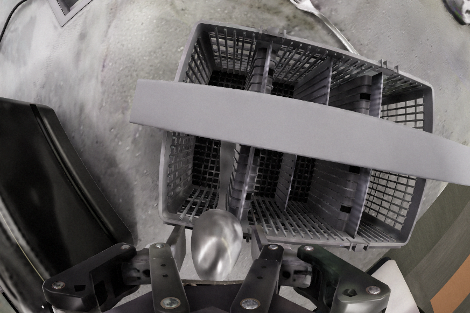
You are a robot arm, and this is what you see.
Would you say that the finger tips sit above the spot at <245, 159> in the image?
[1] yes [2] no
2
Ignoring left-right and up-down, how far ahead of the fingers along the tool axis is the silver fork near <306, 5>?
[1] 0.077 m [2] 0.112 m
2
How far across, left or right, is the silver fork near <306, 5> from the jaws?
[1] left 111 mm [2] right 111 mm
2
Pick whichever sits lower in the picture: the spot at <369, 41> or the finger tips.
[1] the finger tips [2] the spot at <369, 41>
1
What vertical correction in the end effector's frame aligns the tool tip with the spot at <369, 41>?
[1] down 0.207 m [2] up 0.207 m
2
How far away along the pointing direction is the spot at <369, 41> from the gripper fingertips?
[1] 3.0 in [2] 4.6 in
2
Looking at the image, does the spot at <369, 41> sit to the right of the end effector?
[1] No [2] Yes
2
